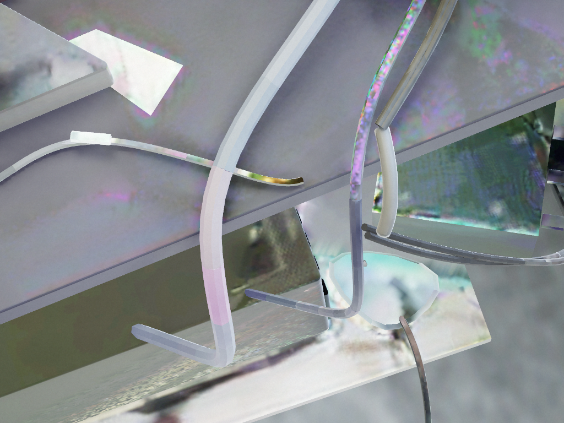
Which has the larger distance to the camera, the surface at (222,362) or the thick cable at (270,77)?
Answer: the surface at (222,362)
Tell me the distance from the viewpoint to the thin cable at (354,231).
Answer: 103.4 cm
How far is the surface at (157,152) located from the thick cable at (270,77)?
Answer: 7.3 cm
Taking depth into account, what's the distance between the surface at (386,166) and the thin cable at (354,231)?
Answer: 4.4 cm
